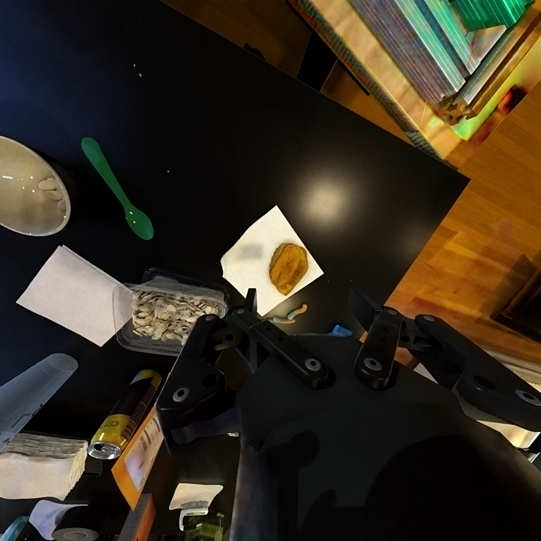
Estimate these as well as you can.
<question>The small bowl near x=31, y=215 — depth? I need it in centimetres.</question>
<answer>Roughly 25.0 centimetres.</answer>
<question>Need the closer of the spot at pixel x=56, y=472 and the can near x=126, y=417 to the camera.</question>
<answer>The can near x=126, y=417.</answer>
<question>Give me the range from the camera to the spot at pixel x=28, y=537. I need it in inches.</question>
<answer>Roughly 33.1 inches.</answer>
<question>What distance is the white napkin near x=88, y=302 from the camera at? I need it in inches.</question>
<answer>Roughly 13.5 inches.</answer>
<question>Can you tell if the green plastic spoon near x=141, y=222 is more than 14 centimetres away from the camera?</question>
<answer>Yep.</answer>
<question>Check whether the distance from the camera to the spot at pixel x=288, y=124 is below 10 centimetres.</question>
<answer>Nope.</answer>
